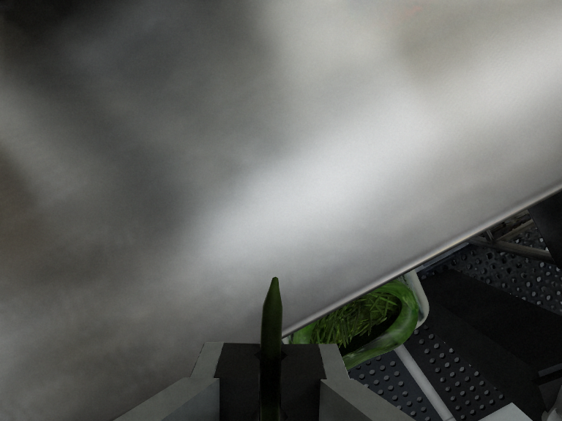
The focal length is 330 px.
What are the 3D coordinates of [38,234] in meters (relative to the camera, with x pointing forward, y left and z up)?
(0.179, 0.132, -0.013)

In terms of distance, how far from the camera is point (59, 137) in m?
0.176

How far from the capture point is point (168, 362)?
0.183 meters

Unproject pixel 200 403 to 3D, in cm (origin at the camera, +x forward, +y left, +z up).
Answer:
(6.3, 1.6, -3.7)

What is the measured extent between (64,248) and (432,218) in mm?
203

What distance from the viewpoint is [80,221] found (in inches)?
7.04

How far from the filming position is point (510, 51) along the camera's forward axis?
177mm

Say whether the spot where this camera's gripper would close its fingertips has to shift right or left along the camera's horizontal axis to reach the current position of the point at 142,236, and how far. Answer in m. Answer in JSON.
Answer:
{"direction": "left", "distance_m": 0.073}

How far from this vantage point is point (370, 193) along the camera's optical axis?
180 millimetres

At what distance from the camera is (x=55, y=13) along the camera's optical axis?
0.173 meters

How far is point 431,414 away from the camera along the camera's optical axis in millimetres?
1058

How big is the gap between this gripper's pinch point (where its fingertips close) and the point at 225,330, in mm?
101

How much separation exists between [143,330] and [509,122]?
23.1 centimetres

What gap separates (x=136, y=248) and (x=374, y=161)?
139 millimetres

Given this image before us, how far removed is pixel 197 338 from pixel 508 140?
8.00 inches

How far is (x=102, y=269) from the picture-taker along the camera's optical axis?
18.0cm

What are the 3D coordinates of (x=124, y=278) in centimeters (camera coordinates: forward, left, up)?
(18.1, 8.6, -3.8)

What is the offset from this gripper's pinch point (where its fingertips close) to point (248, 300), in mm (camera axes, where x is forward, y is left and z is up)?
(93, 15, -8)

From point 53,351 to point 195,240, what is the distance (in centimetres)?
10.1

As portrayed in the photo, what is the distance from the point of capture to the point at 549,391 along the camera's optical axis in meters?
0.514

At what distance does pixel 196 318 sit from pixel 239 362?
11.7 centimetres

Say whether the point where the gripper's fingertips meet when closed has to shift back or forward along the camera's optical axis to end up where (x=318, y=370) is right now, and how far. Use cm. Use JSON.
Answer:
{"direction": "back", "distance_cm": 1.7}
